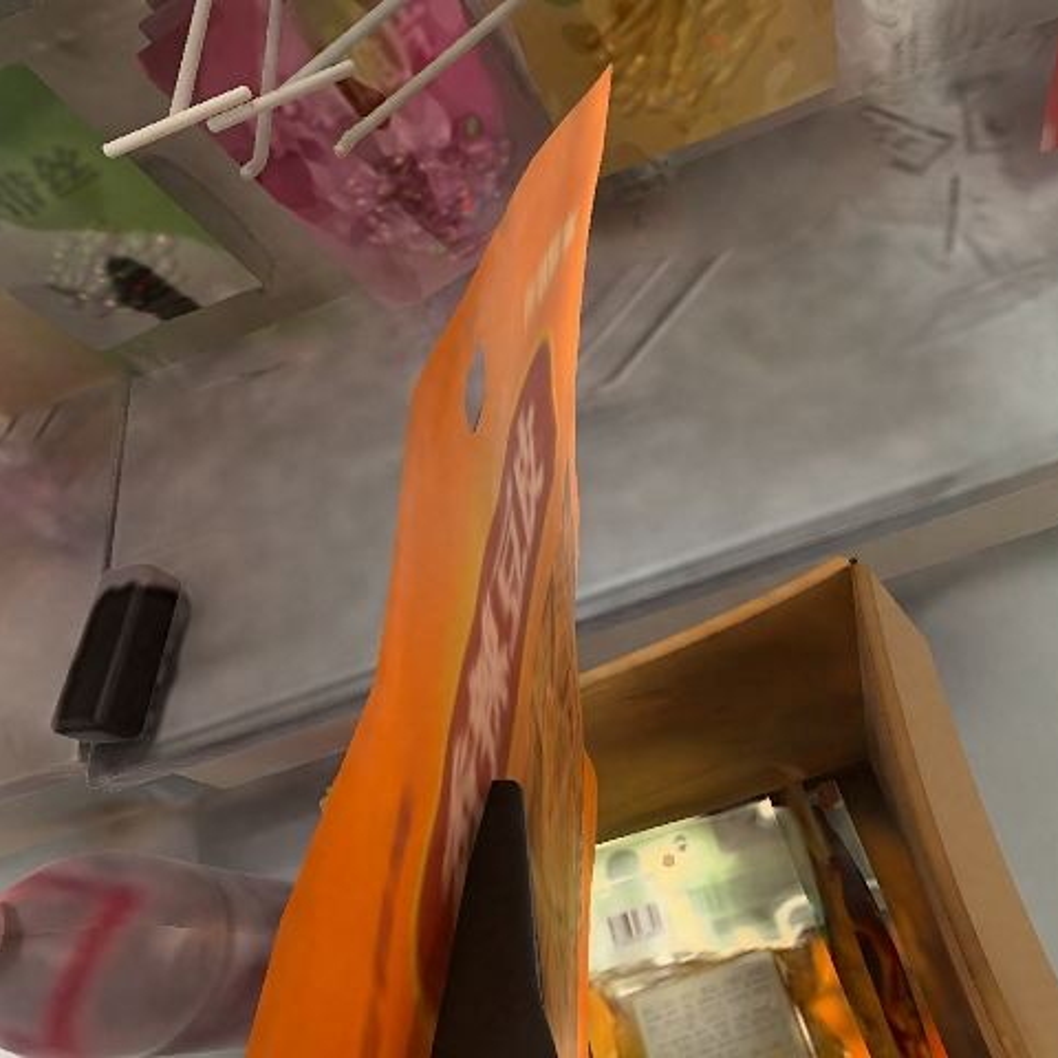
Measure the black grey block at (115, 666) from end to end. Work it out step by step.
Actual size ≈ 11.5 cm
Edges: (90, 742), (150, 564)
Size in the image = √((150 − 90)² + (742 − 564)²) = 188 px
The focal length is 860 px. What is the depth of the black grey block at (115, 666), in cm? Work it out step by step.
Depth = focal length × actual size / size in the image = 860 × 11.5 / 188 = 52.6 cm
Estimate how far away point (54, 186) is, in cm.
44.7
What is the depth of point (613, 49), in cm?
44.4
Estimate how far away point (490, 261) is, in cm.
9.6
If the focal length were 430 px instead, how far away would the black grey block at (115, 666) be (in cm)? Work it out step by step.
Depth = focal length × actual size / size in the image = 430 × 11.5 / 188 = 26.3 cm
